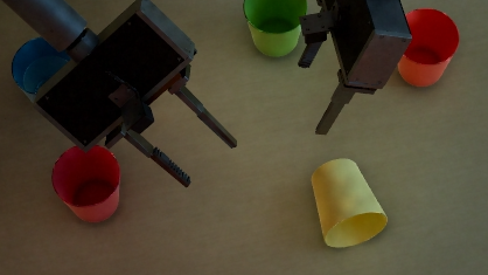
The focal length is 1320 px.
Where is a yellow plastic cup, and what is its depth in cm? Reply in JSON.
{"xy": [341, 187], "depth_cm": 149.7}
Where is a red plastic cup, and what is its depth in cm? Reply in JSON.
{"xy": [97, 186], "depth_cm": 156.1}
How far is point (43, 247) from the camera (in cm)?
153.3
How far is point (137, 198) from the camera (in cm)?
155.9
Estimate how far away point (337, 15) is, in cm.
136.4
